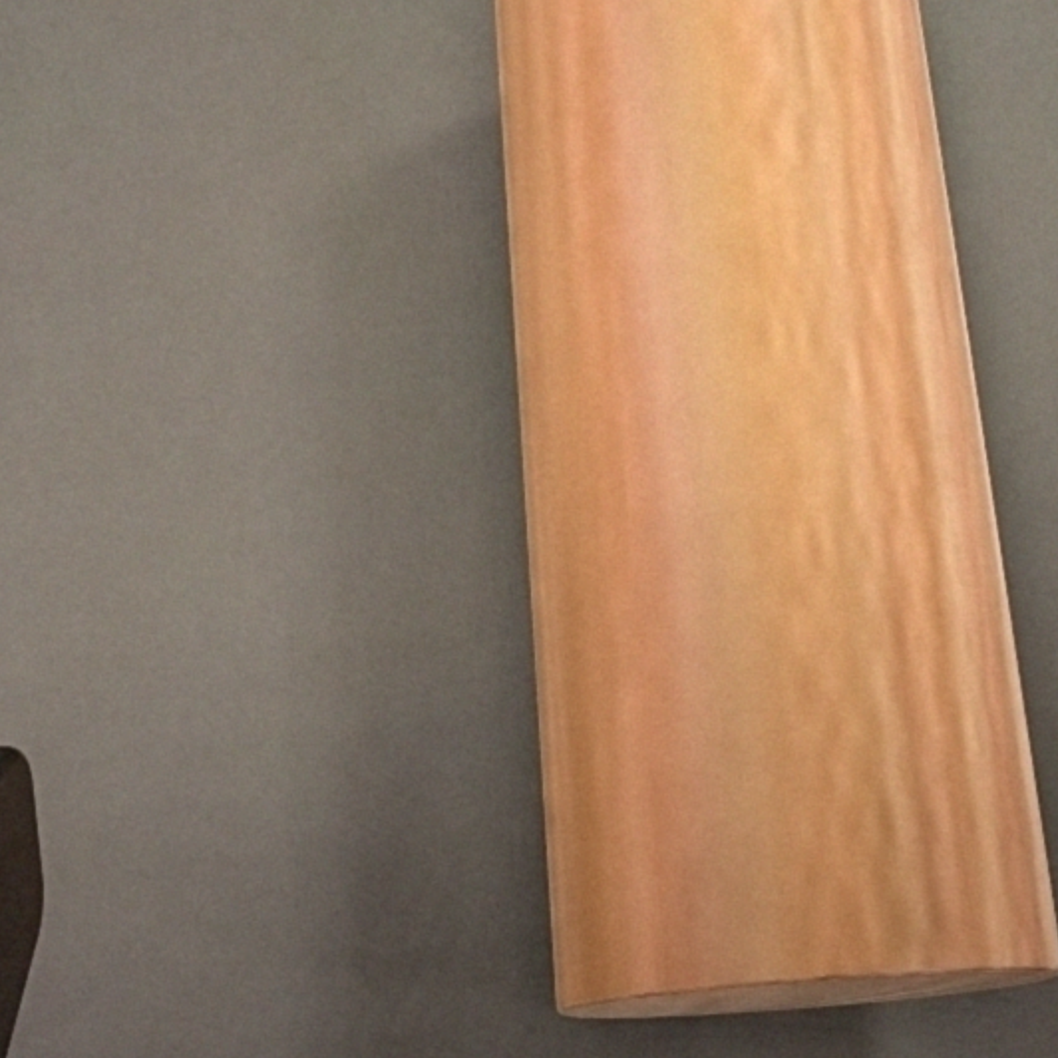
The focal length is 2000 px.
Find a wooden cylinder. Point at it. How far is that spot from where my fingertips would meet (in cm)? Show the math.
Where the fingertips would meet: at (781, 830), depth ≈ 10.8 cm
Wooden cylinder: at (848, 796), depth ≈ 15.7 cm
Forward = object depth − fingertip depth = 15.7 − 10.8 = 4.9 cm
Right of the fingertips ≈ 1.0 cm
Down from the fingertips ≈ 0.9 cm
Straight-line distance = √(forward² + right² + down²) = √(4.9² + 1.0² + 0.9²) = 5.1 cm
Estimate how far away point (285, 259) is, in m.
0.215
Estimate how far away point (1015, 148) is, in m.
0.234
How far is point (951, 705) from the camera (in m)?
0.164
